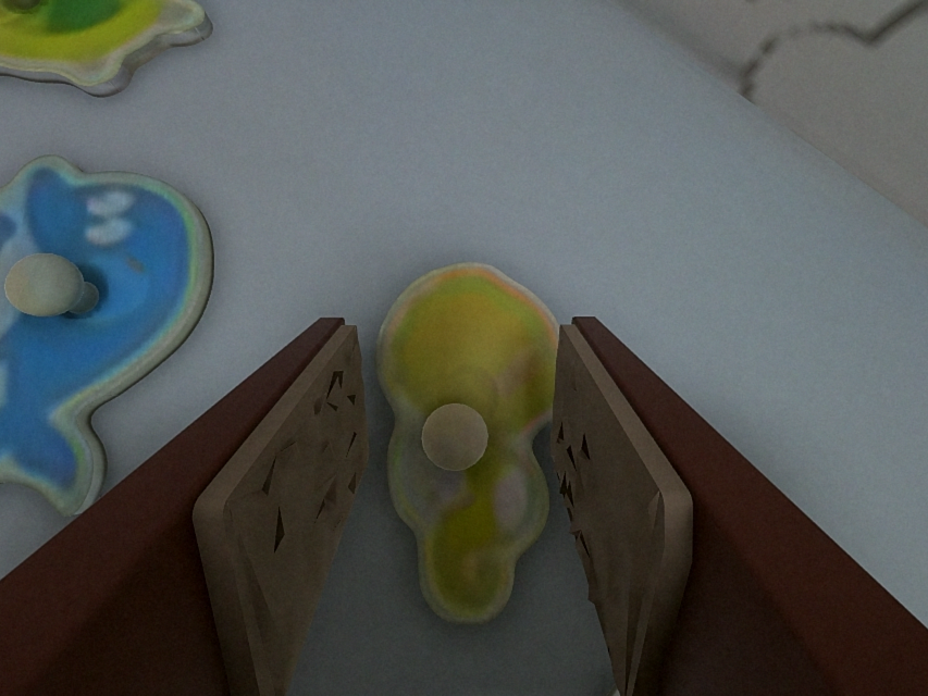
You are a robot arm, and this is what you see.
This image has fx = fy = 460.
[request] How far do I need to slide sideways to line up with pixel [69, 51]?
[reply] Left by 9.0 centimeters.
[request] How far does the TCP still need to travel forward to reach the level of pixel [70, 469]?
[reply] About 1.5 centimeters.
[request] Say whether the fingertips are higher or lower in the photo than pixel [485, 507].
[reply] Higher.
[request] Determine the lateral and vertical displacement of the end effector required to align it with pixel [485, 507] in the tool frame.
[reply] Right by 0.4 centimeters and down by 3.1 centimeters.
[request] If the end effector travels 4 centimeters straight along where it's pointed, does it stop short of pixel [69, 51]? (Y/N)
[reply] Y.
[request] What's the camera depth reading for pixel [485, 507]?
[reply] About 9.2 centimeters.
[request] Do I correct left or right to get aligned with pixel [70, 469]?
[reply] Left.
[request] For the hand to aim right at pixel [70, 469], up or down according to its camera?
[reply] Down.
